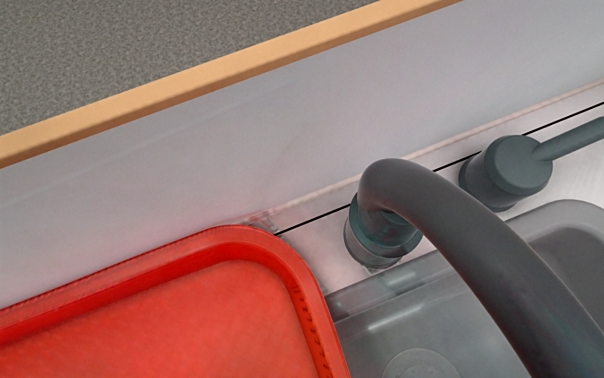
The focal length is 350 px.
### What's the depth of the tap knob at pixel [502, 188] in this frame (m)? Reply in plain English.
The tap knob at pixel [502, 188] sits 0.201 meters from the camera.

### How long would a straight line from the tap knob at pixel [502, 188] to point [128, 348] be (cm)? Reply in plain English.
The vector from the tap knob at pixel [502, 188] to point [128, 348] has a length of 23.9 centimeters.

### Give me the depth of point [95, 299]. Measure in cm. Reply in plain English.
From the viewpoint of this photo, point [95, 299] is 21.2 centimeters away.

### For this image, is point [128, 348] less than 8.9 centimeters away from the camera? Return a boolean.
false

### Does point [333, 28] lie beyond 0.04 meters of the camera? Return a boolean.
true

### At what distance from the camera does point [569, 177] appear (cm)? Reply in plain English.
Point [569, 177] lies at roughly 23.9 centimeters from the camera.

